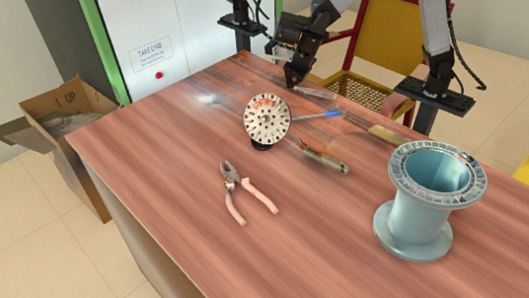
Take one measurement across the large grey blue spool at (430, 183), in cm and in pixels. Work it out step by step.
Actual size ~ 22.8 cm
Edge pixels: (389, 251), (454, 147)
Size in the image = sqrt((454 - 389)**2 + (251 - 147)**2) = 123 px
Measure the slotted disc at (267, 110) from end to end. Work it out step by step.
Actual size ~ 12.8 cm
Edge pixels: (267, 92), (267, 143)
Size in the image = 143 - 92 = 51 px
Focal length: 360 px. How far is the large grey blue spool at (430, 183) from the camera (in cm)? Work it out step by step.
Distance from the camera = focal length * actual size / size in the image = 360 * 22.8 / 123 = 66.7 cm
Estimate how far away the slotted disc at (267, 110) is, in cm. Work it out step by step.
Distance from the camera = focal length * actual size / size in the image = 360 * 12.8 / 51 = 90.4 cm
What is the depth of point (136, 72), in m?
1.486
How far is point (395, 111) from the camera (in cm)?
123.0
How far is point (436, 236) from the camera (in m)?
0.715
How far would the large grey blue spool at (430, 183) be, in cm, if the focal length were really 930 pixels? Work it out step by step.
Distance from the camera = focal length * actual size / size in the image = 930 * 22.8 / 123 = 172.4 cm
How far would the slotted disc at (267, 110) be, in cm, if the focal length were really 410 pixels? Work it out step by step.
Distance from the camera = focal length * actual size / size in the image = 410 * 12.8 / 51 = 102.9 cm
